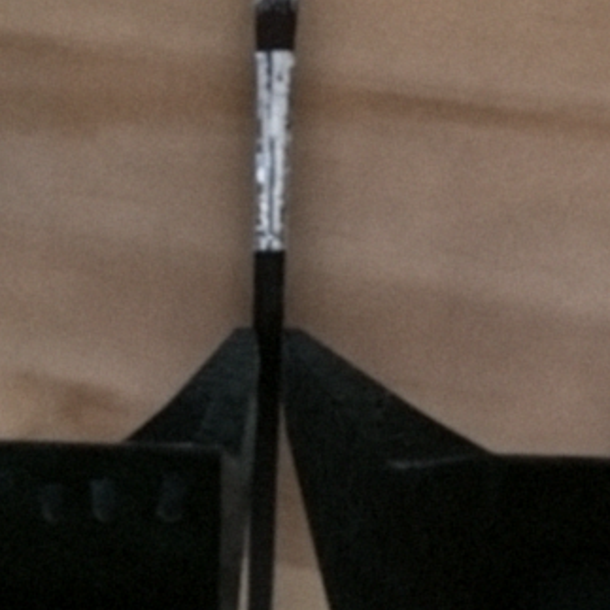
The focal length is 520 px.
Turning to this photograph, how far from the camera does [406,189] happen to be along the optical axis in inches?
5.19

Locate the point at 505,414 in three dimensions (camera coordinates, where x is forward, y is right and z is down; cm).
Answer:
(15.3, 4.9, 2.7)

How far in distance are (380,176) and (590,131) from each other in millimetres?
46

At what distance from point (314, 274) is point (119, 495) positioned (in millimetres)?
101

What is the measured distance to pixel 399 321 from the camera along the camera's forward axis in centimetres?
14.2

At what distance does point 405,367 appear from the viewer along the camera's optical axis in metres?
0.146

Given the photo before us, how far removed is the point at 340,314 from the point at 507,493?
0.098 m

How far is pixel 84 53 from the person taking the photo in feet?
0.372

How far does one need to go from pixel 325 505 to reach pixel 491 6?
110mm

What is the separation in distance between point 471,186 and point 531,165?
1.4 centimetres

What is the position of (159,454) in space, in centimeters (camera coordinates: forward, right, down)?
(3.8, -1.1, 1.1)

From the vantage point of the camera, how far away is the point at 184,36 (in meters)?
0.115

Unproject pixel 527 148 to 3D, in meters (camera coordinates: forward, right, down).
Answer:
(0.132, 0.049, -0.037)

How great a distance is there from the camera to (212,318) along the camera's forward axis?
0.449 ft

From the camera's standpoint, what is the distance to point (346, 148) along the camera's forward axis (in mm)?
127

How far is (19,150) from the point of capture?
11.8cm

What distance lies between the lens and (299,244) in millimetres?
133
